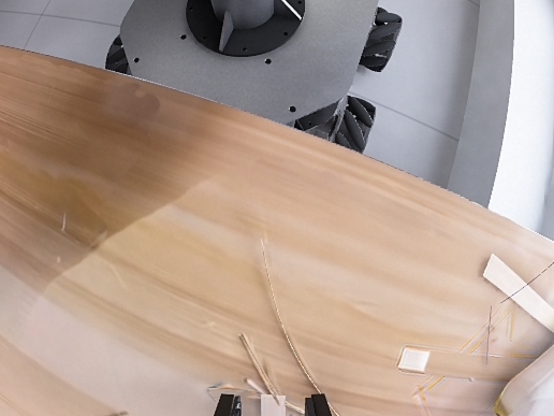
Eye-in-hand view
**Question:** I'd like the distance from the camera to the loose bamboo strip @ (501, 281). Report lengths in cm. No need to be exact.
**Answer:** 15 cm

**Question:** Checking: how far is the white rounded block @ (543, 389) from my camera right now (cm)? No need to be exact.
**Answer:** 12 cm

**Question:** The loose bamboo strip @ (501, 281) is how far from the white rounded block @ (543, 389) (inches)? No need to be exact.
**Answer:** 3 in

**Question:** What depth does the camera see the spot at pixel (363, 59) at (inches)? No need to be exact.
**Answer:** 31 in

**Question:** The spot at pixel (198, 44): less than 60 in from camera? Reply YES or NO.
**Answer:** YES

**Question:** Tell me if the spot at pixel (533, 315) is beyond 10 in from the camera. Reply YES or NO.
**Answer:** NO

